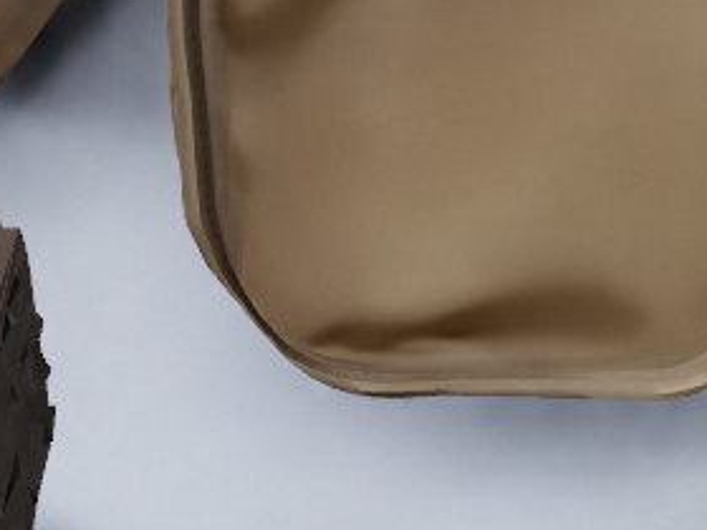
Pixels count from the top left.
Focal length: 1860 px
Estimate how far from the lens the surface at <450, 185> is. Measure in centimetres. Depth: 26 centimetres.
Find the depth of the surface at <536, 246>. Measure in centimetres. Roughly 26 centimetres from the viewpoint.
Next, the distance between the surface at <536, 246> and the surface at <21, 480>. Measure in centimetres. approx 11 centimetres
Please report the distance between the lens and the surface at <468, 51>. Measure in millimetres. That's 247 millimetres.
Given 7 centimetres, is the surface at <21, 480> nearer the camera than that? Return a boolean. false
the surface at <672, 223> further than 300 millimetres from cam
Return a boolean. false
